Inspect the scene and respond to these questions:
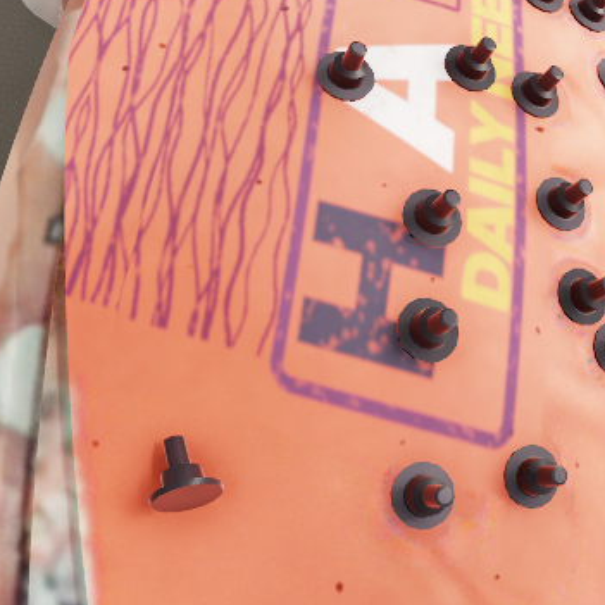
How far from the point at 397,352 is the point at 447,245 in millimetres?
28

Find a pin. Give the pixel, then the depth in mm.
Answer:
(419,500), 131 mm

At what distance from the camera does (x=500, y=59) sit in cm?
17.2

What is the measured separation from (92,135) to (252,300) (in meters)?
0.05

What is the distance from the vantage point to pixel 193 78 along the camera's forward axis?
0.501 ft

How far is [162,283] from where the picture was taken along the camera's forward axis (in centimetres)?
13.9

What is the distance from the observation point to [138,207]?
14.2 centimetres

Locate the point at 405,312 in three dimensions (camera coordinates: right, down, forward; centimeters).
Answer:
(2.2, 0.2, 14.5)

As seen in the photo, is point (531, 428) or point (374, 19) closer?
point (531, 428)

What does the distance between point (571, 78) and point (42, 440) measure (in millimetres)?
163

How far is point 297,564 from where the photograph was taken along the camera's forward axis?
5.07 inches

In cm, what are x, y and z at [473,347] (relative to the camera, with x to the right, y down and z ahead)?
(3.8, 0.9, 14.8)

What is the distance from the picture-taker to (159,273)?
0.14 meters

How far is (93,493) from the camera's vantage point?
125 millimetres

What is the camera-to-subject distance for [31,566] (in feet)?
0.40

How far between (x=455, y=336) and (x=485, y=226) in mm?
29
